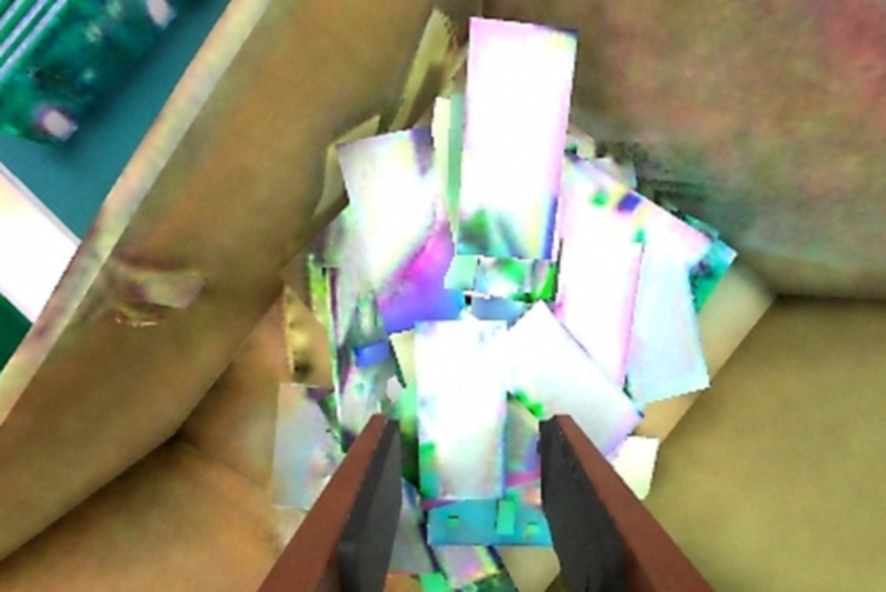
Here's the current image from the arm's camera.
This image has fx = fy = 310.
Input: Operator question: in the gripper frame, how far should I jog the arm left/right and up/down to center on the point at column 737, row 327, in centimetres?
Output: In gripper coordinates, pointing the fingers straight at the point at column 737, row 327 calls for a shift of 11.5 centimetres to the right and 2.3 centimetres up.
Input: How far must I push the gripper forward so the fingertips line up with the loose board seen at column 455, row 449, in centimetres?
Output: About 1.3 centimetres.
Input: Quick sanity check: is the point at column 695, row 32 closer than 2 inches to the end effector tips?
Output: no
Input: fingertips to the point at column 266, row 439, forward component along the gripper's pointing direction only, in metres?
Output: I'd say 0.048 metres.
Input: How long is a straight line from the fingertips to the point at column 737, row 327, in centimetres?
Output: 12.9 centimetres, roughly.
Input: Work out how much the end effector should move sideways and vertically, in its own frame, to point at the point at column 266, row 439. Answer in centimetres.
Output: Move 8.6 centimetres to the left and 2.6 centimetres down.
